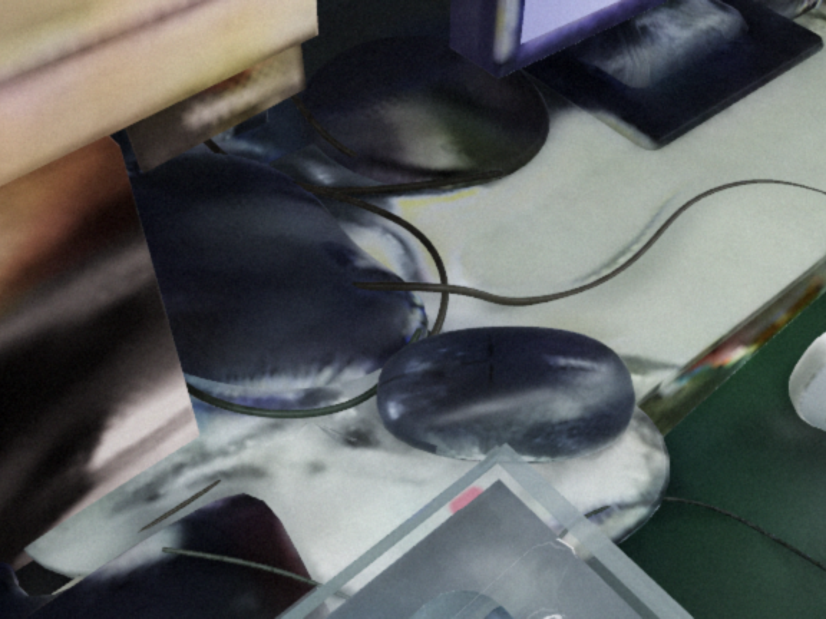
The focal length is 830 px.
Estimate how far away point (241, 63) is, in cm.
27.4
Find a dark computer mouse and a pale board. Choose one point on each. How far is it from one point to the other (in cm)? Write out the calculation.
Dark computer mouse: pixel (547, 373), depth ≈ 35.7 cm
Pale board: pixel (594, 192), depth ≈ 49.9 cm
Difference across the image ≈ 10.5 cm
Depth difference = 49.9 − 35.7 = 14.2 cm
Total distance = √(difference across the image² + depth difference²) = √(10.5² + 14.2²) = 17.7 cm
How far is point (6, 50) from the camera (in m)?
0.21
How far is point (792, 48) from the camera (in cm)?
62.3
